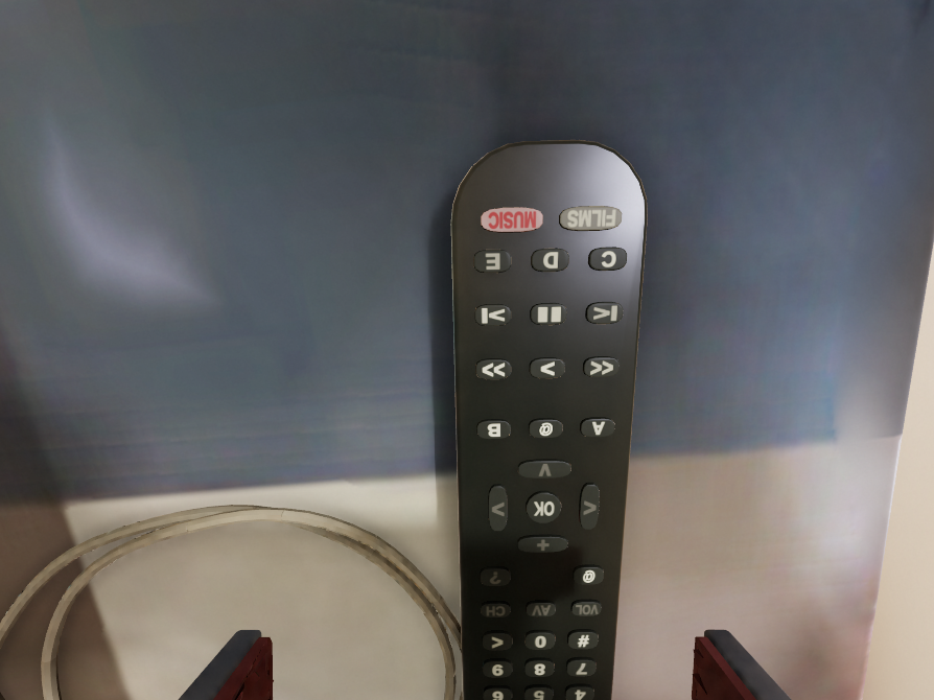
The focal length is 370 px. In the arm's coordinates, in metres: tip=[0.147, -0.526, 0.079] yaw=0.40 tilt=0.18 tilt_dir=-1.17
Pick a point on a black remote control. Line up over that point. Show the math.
Black remote control: at (532, 423)
Spot straight below the gripper: (480, 538)
Offset right in the picture ~ 0.015 m
Offset up in the picture ~ 0.039 m
Picture right, in the arm's axes = (cos(yaw), sin(yaw)) = (cos(0.40), sin(0.40)) = (0.921, 0.389)
Picture up, in the arm's axes = (-sin(yaw), cos(yaw)) = (-0.389, 0.921)
Move = offset right * picture right + offset up * picture up = 0.015 * (0.921, 0.389) + 0.039 * (-0.389, 0.921) = (-0.001, 0.042) m
Goal = tip + move = (0.147, -0.526) + (-0.001, 0.042) = (0.146, -0.484) m
Distance to move = sqrt((-0.001)**2 + 0.042**2) = 0.042 m
Lined up to begin with (within 0.02 m)? 0.042 >= 0.02, so no
